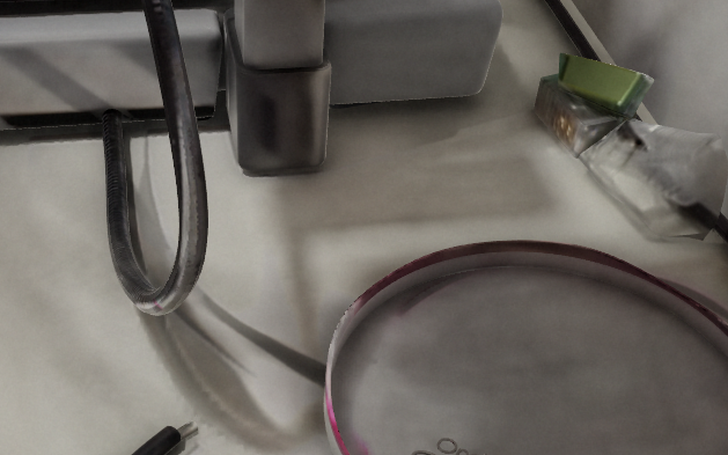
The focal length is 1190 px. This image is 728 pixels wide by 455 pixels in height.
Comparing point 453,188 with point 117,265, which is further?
point 453,188

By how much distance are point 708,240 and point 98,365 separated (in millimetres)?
286

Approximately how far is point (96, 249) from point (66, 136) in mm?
88

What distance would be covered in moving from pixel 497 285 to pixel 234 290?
114mm

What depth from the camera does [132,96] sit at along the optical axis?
578mm

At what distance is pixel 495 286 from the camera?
0.52 metres

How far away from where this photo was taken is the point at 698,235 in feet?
1.81

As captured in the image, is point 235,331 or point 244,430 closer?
point 244,430

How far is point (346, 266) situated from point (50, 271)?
12.8 cm

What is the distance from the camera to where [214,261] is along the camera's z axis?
525 mm

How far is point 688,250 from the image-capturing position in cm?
55.2

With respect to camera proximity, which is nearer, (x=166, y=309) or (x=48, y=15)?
(x=166, y=309)

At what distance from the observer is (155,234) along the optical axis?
1.760 feet

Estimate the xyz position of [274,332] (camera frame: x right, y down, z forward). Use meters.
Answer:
(-0.037, 0.044, 0.493)

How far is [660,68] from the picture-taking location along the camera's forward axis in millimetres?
625

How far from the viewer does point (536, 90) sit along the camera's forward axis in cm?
64.9

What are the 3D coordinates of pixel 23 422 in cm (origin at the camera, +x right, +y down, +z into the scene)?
(-12.8, 7.3, 44.9)
